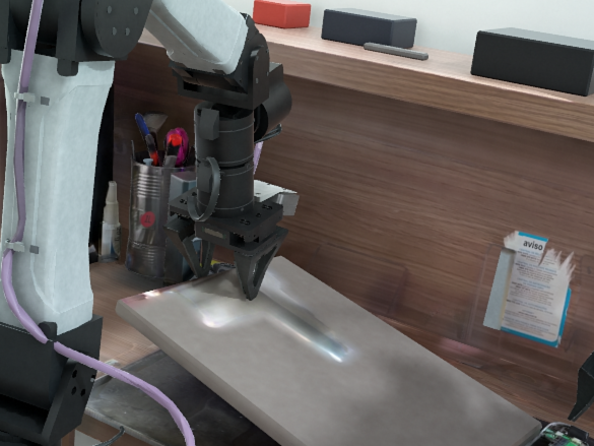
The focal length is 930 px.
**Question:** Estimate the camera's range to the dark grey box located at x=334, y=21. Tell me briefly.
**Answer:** Roughly 107 cm from the viewpoint.

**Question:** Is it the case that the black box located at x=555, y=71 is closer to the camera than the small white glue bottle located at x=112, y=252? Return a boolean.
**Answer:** True

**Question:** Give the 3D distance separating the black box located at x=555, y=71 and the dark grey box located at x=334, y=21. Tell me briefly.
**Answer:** Best guess: 29 cm.

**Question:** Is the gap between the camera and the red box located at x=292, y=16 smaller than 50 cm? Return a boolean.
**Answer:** False

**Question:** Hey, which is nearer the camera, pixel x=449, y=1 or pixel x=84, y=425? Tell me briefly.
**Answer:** I'd say pixel x=84, y=425.

